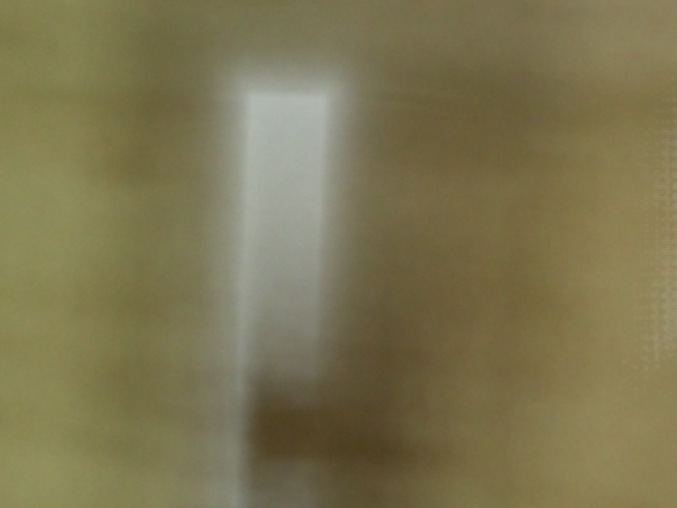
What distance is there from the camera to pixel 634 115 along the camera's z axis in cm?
11.5

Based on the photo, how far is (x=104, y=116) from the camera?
0.11 metres

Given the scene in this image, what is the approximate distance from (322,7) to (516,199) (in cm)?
2.7

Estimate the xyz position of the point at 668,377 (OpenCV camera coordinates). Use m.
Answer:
(0.032, 0.012, 0.113)

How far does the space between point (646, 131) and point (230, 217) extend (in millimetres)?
42

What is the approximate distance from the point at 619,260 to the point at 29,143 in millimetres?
60

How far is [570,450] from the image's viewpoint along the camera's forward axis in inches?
4.43

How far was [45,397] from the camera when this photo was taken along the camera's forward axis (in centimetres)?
11.1

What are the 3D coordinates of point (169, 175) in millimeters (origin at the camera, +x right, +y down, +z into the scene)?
(-17, -8, 112)

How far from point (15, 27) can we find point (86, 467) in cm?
4.5

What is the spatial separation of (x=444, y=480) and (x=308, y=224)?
1.14 inches

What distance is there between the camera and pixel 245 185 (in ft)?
0.37

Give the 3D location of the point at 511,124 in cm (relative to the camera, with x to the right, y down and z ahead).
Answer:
(1.7, -1.3, 11.4)

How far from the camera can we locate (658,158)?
0.11 metres

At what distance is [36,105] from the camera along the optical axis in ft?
0.37

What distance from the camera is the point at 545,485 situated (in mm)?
112

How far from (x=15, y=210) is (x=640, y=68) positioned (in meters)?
0.06

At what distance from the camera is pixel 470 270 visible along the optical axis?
11.3 centimetres
